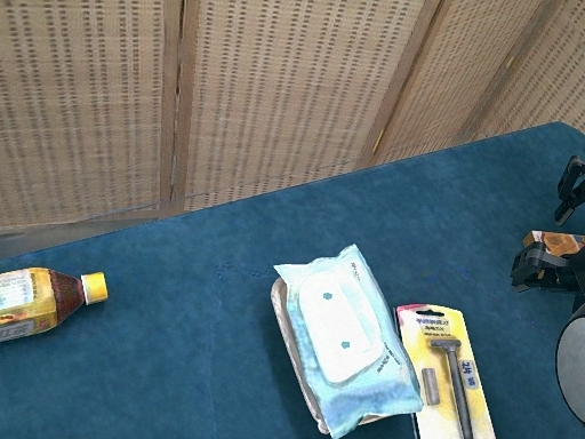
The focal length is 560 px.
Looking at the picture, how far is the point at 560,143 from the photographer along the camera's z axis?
3.333 ft

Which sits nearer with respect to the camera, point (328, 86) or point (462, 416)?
point (462, 416)

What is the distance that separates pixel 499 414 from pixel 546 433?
59 millimetres

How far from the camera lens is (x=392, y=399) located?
0.572m

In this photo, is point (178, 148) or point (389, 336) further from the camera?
point (178, 148)

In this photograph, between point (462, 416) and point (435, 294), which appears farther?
point (435, 294)

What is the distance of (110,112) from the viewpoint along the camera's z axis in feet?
4.066

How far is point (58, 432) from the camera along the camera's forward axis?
0.554 m

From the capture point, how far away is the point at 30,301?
1.860ft

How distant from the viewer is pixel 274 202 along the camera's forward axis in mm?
790

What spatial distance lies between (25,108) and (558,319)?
1.083 metres

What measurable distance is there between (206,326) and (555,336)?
0.470m

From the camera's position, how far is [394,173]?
0.878m

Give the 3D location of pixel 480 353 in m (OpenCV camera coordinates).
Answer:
(0.241, 0.172, 0.712)

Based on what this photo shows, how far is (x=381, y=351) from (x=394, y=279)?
18.8cm

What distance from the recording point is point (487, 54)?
4.618 ft

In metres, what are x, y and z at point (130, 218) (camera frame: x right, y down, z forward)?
(-0.454, -0.002, 1.561)
